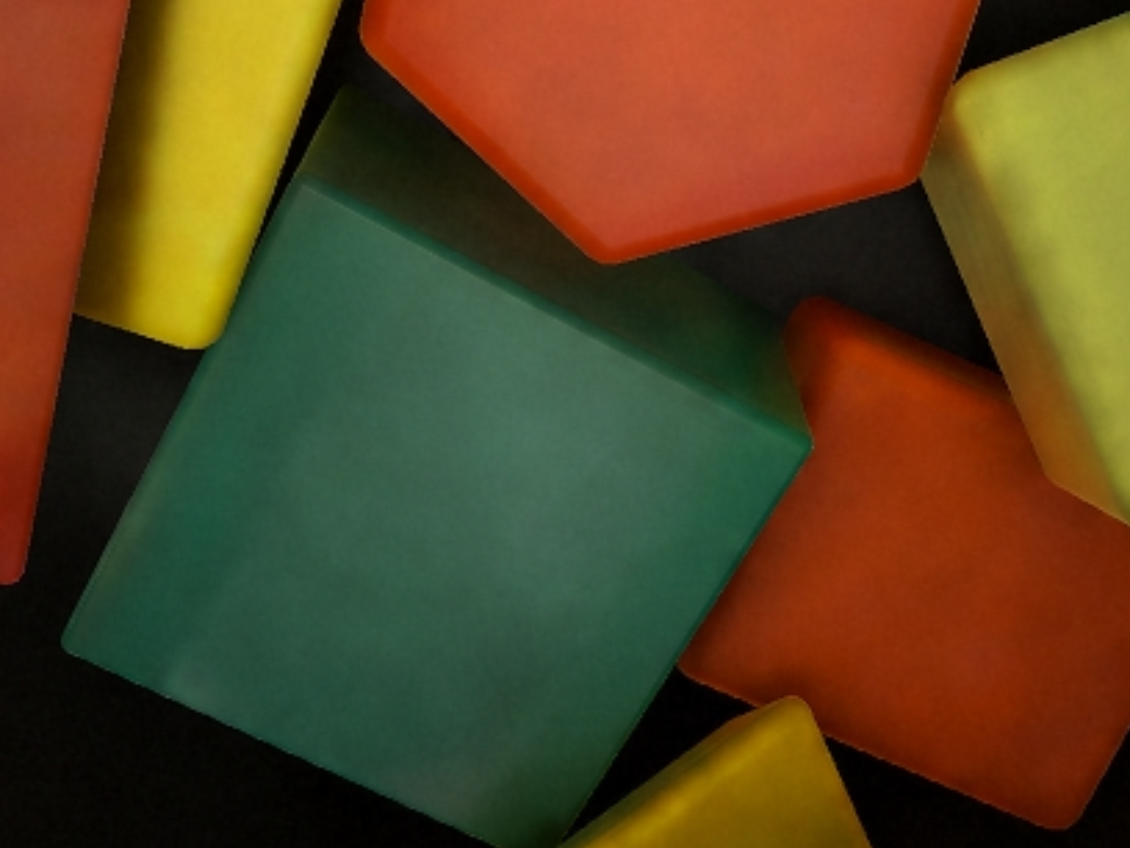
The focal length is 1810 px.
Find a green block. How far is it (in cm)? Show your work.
Position in the image: (546, 461)
Opposite edges: (199, 363), (704, 617)
Size in pixels = √((704 - 199)² + (617 - 363)²) = 565 px
Real size ≈ 3.8 cm
Depth = focal length × real size / size in pixels = 1810 × 3.8 / 565 = 12.2 cm
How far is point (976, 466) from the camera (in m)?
0.128
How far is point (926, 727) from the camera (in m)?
0.133
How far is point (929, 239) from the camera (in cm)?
14.1
